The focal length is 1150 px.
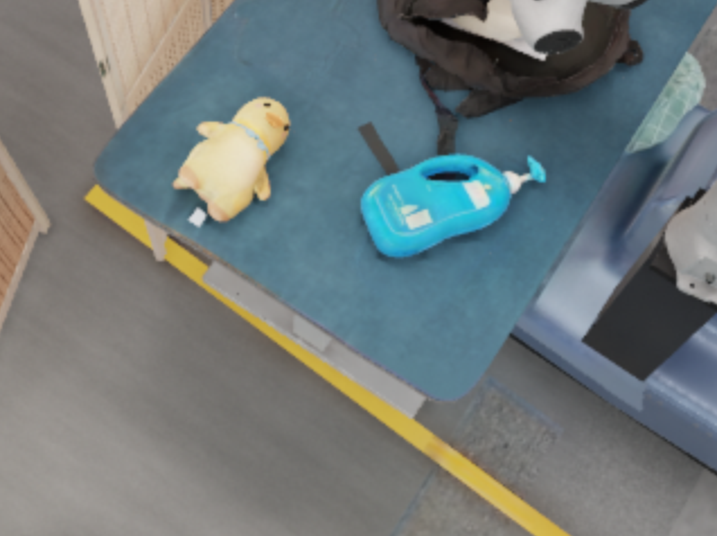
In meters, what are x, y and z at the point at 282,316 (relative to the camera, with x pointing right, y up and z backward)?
(-0.166, -0.106, -2.544)

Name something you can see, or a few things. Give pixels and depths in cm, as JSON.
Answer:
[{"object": "yellow plush toy", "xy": [217, 163], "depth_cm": 176.0}, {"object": "blue pump bottle", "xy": [411, 228], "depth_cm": 179.4}]

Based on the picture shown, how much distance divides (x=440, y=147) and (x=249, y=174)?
0.329 meters

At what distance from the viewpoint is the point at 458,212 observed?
1.810 m

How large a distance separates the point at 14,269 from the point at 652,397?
1.354 m

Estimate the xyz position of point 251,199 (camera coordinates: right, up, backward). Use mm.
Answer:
(-169, 109, -1818)

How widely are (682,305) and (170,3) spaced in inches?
41.66

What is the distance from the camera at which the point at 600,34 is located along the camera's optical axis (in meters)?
2.004

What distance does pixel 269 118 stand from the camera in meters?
1.797

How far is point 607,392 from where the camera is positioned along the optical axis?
238.1 centimetres

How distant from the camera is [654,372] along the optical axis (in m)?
2.265

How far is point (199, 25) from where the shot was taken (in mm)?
2381

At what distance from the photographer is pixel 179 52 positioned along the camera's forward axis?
7.449 feet

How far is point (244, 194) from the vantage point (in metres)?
1.793
